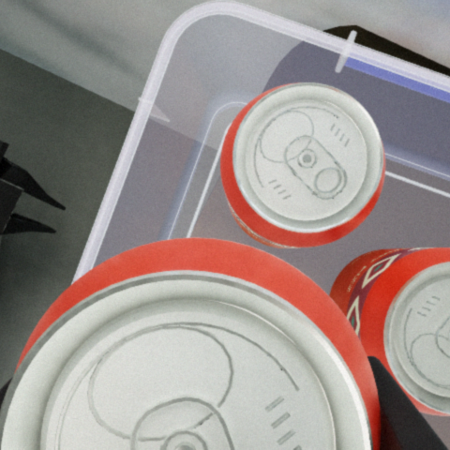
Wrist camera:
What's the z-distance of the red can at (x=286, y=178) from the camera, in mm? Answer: About 228 mm from the camera.
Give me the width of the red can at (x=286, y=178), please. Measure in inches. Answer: About 2.4 in, judging by the image.
